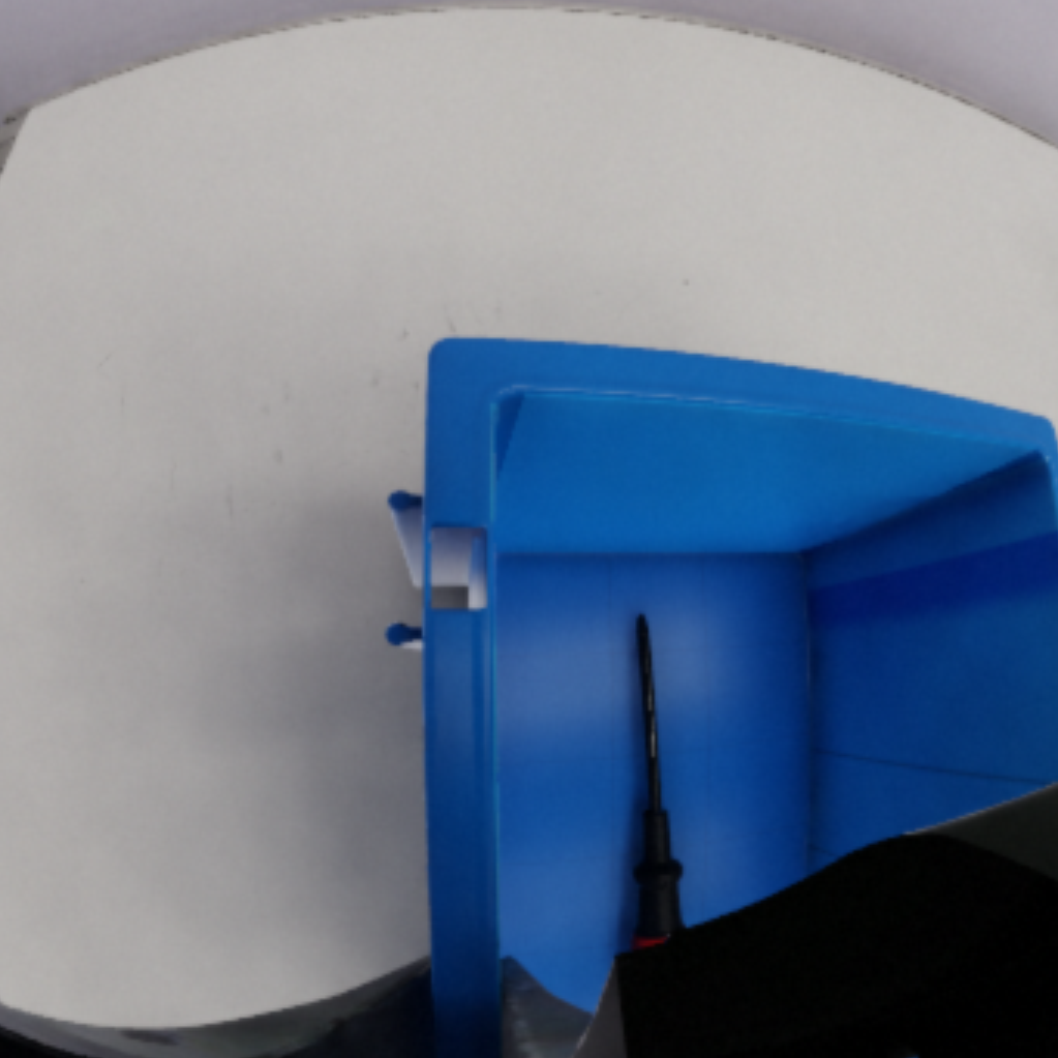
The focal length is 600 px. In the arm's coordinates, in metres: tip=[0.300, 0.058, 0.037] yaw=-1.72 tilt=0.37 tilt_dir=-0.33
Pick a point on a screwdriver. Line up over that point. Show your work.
Screwdriver: at (656, 833)
Spot straight below the gripper: (466, 814)
Gap right in the image ≈ 0.059 m
Gap up in the image ≈ -0.001 m
Image right, in the arm's axes = (cos(yaw), sin(yaw)) = (cos(-1.72), sin(-1.72)) = (-0.149, -0.989)
Image up, in the arm's axes = (-sin(yaw), cos(yaw)) = (0.989, -0.149)
Move = gap right * image right + gap up * image up = 0.059 * (-0.149, -0.989) + (-0.001) * (0.989, -0.149) = (-0.010, -0.058) m
Goal = tip + move = (0.300, 0.058) + (-0.010, -0.058) = (0.290, 0.000) m
Length of the move = sqrt((-0.010)^2 + (-0.058)^2) = 0.059 m
Already lined up (within 0.02 m)? 0.059 >= 0.02, so no
